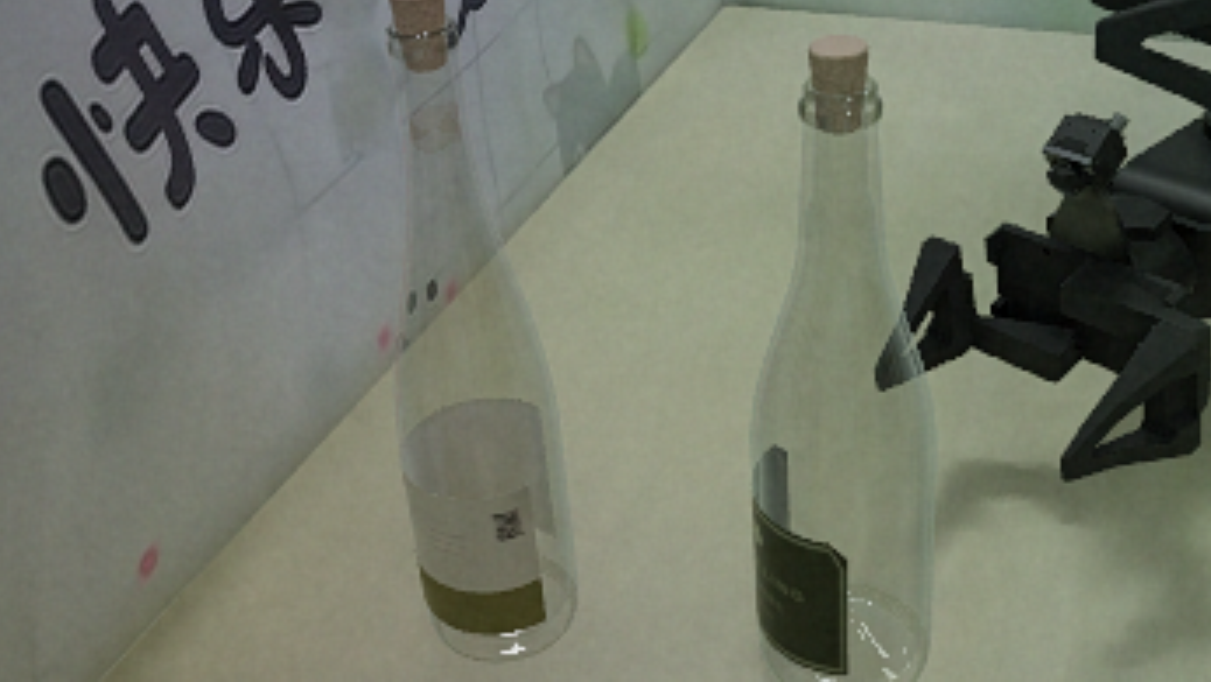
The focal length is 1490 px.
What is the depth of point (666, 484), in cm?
81.3
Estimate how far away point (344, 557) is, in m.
0.78
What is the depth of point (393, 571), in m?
0.77
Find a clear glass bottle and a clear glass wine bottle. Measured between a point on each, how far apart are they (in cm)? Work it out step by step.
Clear glass bottle: pixel (831, 585), depth ≈ 62.5 cm
Clear glass wine bottle: pixel (502, 592), depth ≈ 68.0 cm
Gap across the image ≈ 14.2 cm
Depth gap = 68.0 - 62.5 = 5.5 cm
Straight-line distance = √(gap across the image² + depth gap²) = √(14.2² + 5.5²) = 15.2 cm
